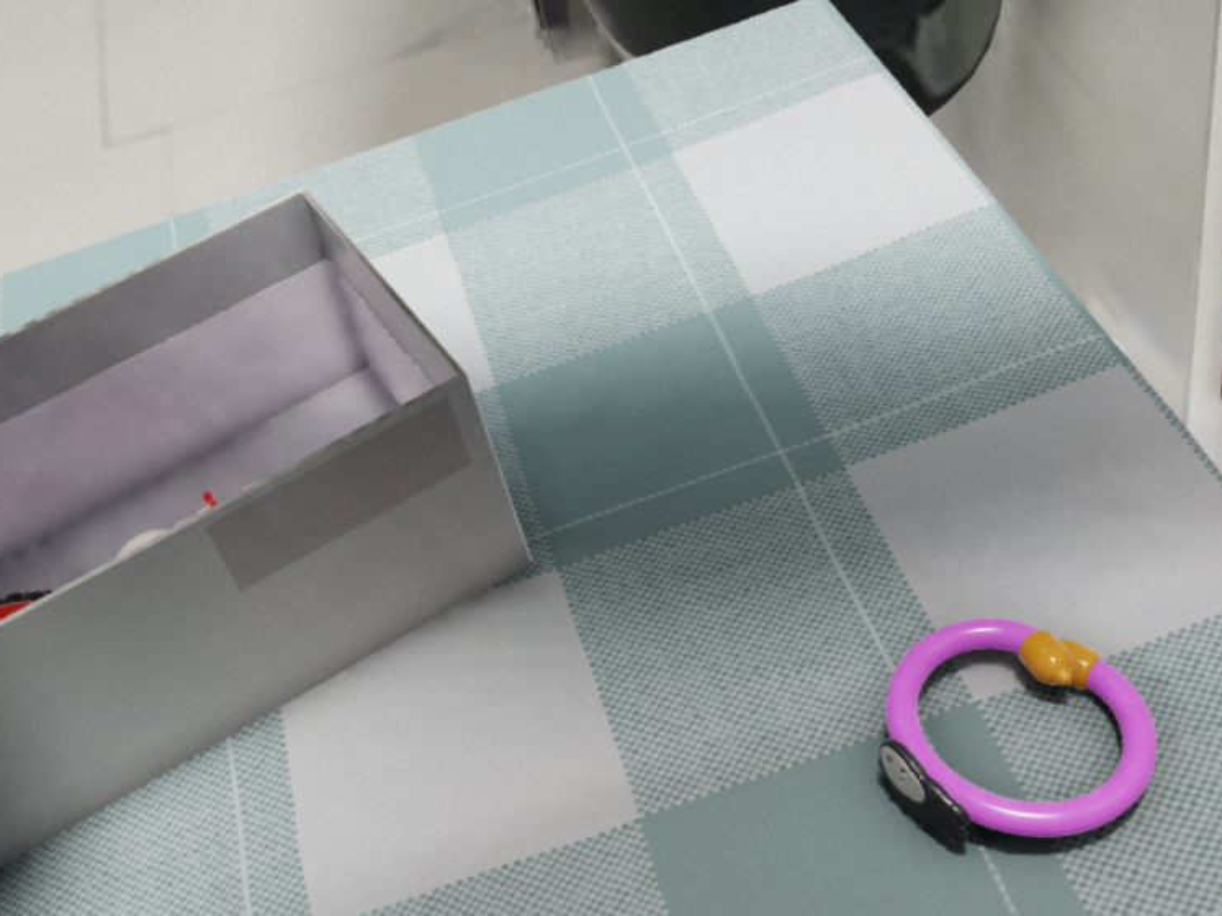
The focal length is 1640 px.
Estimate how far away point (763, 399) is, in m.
0.44
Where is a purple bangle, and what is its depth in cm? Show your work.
Pixel: (936, 799)
Edge pixels: (888, 731), (1154, 731)
Apparent size = 1154 − 888 = 266 px
True size ≈ 5.3 cm
Depth = focal length × true size ÷ apparent size = 1640 × 5.3 ÷ 266 = 32.7 cm
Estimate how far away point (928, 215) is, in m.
0.47
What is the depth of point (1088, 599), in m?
0.37
